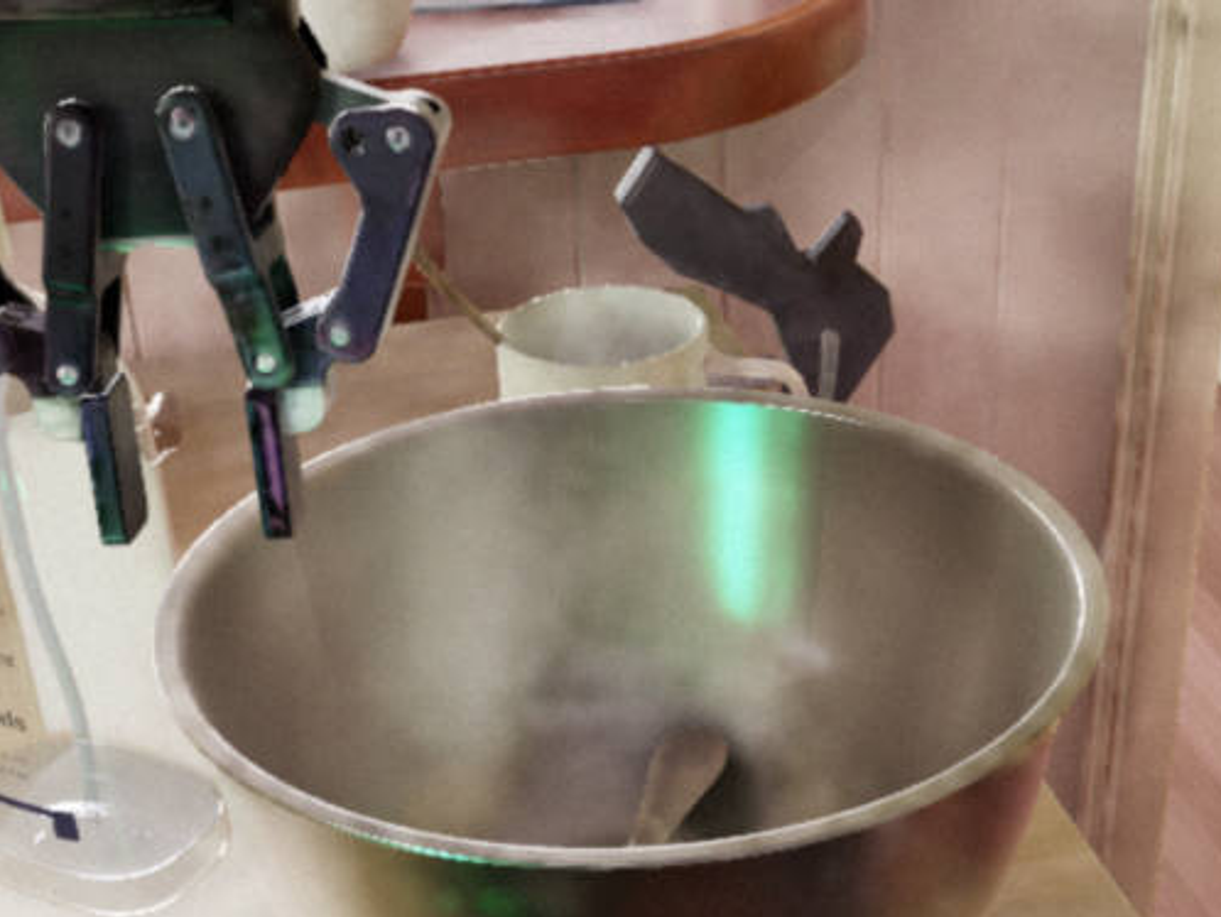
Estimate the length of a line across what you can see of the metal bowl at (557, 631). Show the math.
Actual size ≈ 20.9 cm
Opposite edges: (198, 750), (1049, 750)
Size in pixels = 1049 - 198 = 851 px
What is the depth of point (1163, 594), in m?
1.317
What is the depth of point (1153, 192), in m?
1.179
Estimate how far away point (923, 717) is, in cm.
66.1
